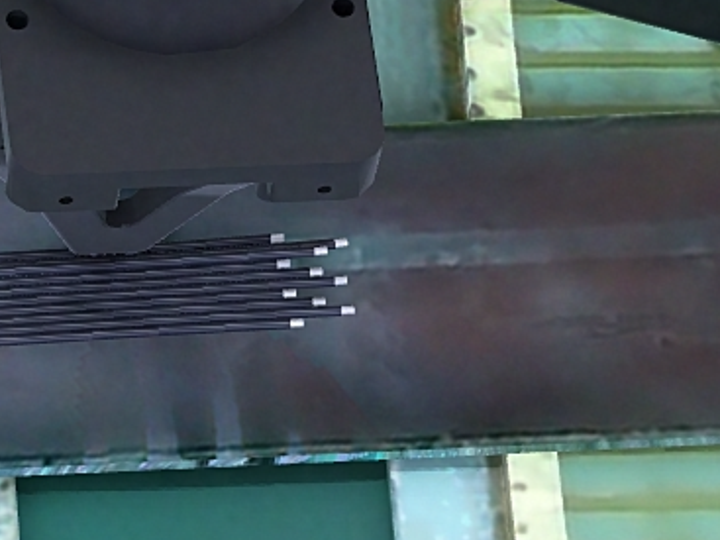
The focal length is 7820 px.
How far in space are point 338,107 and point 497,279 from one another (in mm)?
122

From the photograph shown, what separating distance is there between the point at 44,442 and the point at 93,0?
0.403 feet

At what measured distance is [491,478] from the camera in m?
1.448

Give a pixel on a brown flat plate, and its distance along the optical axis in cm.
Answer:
[516, 232], 146.5 cm

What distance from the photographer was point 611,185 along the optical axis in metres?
1.472

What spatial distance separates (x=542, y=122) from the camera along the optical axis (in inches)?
58.17

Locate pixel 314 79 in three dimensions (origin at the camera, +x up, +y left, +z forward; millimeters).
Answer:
(33, 8, 1346)

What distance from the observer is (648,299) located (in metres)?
1.461

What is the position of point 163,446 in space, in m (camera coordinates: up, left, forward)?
(-0.032, 0.036, 1.433)

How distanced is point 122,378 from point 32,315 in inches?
0.80

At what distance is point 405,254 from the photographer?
4.789ft

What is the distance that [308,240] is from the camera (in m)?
1.457

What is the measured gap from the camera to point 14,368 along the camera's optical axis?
1438mm

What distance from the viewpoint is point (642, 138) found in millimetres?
1478
